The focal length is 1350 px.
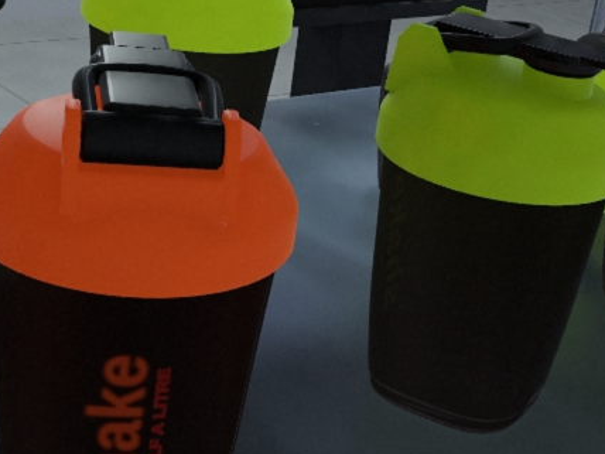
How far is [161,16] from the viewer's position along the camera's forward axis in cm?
52.5

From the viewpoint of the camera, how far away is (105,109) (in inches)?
12.87

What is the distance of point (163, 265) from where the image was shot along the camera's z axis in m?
0.328

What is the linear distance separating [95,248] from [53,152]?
1.10 inches

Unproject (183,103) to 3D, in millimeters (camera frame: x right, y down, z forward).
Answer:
(-29, -30, 333)

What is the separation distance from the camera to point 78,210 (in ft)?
1.069

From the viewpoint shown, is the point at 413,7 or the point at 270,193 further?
the point at 413,7

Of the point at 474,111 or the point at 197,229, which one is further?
the point at 474,111

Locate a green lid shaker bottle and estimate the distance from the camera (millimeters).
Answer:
(502, 297), 442 millimeters

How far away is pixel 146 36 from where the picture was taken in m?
0.385

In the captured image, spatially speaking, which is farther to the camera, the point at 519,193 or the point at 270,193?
the point at 519,193

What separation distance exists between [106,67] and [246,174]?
1.80 inches

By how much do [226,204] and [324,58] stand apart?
0.758 m

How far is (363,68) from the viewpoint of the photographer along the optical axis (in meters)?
1.087

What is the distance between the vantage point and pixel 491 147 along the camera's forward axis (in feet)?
1.380

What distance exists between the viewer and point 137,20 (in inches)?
20.78

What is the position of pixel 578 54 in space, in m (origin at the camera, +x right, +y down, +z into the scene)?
(0.089, -0.056, 0.432)
